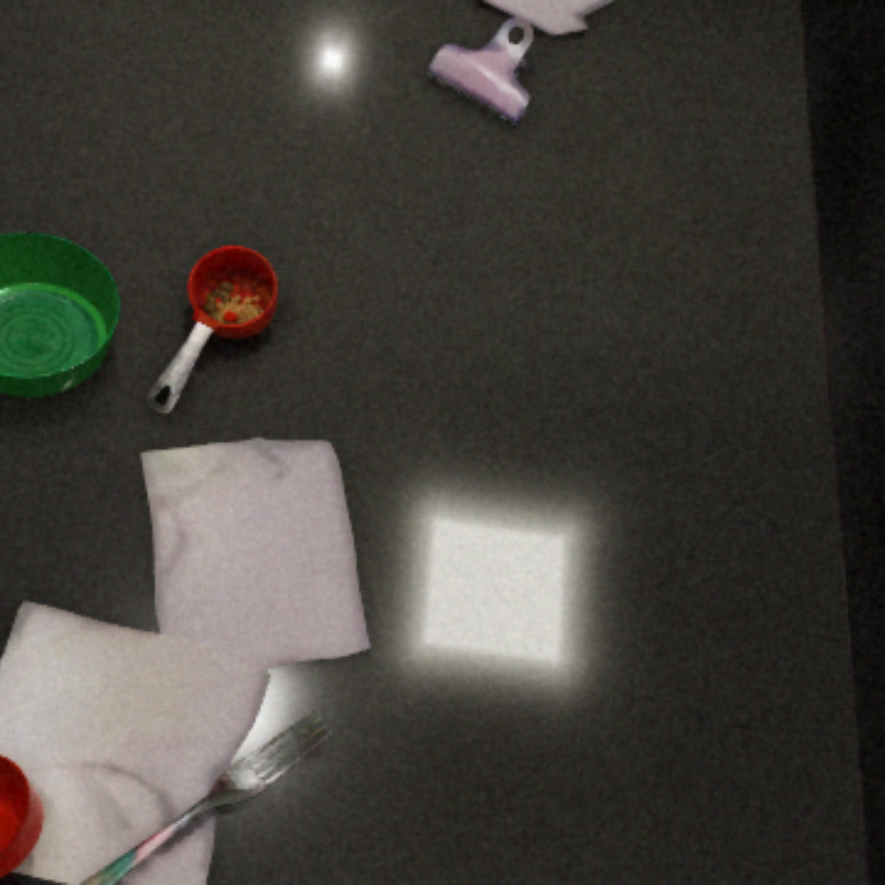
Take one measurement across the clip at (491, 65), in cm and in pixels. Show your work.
Actual span ≈ 8.6 cm
Edges: (471, 100), (519, 17)
Span in pixels = √((519 - 471)² + (100 - 17)²) = 96 px
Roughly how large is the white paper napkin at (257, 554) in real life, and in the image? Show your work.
Actual span ≈ 13.2 cm
Edges: (155, 567), (353, 542)
Span in pixels = √((353 - 155)² + (567 - 542)²) = 200 px
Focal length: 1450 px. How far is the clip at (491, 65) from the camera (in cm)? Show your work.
Depth = focal length · actual span / span in pixels = 1450 · 8.6 / 96 = 129.9 cm
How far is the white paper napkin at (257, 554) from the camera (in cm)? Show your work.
Depth = focal length · actual span / span in pixels = 1450 · 13.2 / 200 = 95.7 cm
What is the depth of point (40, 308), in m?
1.027
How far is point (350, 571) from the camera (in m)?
0.990
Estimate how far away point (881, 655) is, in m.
2.158
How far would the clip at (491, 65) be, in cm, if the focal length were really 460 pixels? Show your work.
Depth = focal length · actual span / span in pixels = 460 · 8.6 / 96 = 41.2 cm
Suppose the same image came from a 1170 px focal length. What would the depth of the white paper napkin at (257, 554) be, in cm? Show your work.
Depth = focal length · actual span / span in pixels = 1170 · 13.2 / 200 = 77.2 cm
